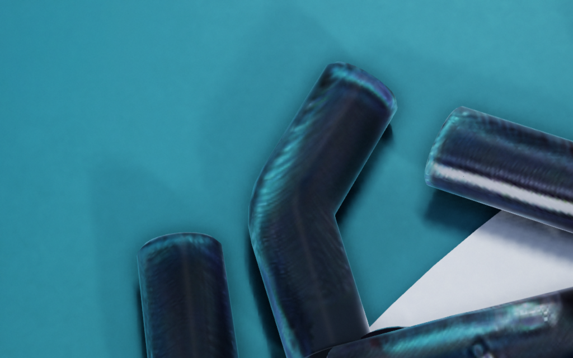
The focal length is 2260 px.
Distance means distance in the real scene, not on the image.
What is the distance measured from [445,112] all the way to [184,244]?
3.30 inches

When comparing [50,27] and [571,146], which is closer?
[571,146]

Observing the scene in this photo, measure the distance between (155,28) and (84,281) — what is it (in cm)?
7.4

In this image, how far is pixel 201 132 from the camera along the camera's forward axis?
2.017 feet

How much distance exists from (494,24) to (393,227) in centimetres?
6.4

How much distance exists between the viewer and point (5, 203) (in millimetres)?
611

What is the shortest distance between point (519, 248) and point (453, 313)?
0.082 feet

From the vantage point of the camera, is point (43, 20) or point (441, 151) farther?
point (43, 20)

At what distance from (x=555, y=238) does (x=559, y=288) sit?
0.045ft

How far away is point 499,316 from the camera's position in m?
0.557

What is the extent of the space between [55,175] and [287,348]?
0.084 meters

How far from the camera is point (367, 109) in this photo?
59.3 cm

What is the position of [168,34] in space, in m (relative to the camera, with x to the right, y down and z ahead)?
(-0.032, -0.040, 0.623)

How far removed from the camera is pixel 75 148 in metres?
0.615

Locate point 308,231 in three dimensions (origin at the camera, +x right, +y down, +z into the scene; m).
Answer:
(0.006, 0.013, 0.582)

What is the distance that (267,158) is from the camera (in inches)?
24.10

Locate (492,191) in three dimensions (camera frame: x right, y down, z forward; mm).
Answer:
(54, 3, 588)

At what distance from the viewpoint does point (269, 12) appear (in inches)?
24.55

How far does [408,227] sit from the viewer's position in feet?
1.987

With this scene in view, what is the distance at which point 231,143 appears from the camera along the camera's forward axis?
2.013 feet
